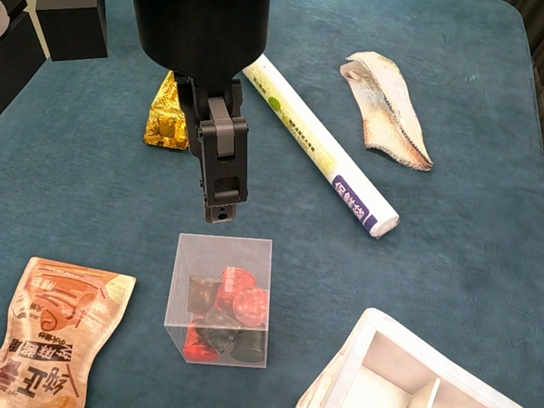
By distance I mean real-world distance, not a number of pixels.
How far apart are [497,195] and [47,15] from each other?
55.9 centimetres

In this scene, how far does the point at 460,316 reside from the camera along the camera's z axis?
49.7 centimetres

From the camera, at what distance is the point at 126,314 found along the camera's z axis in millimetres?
463

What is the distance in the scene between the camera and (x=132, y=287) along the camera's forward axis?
467 mm

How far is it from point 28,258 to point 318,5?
602 mm

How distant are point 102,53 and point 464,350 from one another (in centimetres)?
44.2

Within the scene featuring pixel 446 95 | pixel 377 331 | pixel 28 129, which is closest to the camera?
pixel 377 331

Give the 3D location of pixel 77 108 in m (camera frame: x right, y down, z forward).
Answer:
(-0.257, -0.127, 0.608)

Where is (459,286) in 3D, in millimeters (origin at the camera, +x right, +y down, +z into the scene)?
(211, 93, 517)

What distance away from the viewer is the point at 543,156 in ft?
2.103

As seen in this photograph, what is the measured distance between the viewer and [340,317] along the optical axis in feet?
1.586

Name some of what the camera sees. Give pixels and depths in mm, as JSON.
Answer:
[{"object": "clear box", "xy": [233, 270], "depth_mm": 377}]

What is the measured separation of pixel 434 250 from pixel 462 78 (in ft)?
1.062

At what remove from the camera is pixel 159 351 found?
0.447 m

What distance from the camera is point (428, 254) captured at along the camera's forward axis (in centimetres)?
53.6

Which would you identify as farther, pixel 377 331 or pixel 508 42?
pixel 508 42

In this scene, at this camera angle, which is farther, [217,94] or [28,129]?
[28,129]

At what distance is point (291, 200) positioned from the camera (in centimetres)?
55.9
